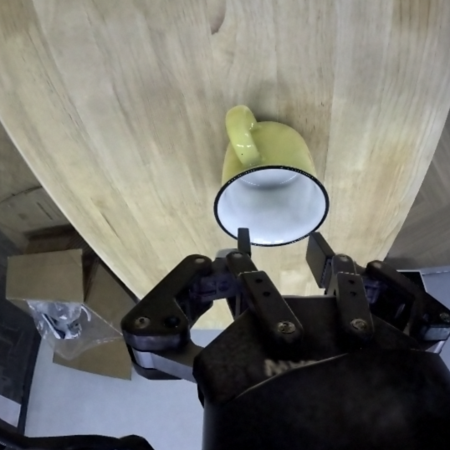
Query: From what the wrist cam shows, up or down to be dead-on point (x=397, y=54)?
Result: up
Query: hmm, point (x=397, y=54)... left of my hand or right?
Result: right
Query: The yellow mug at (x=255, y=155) sideways from the fingers: how far?
Result: left 1.4 centimetres
Query: Along the gripper's own up/down axis, how far is the yellow mug from the gripper's pointing line?
Result: up 5.4 centimetres
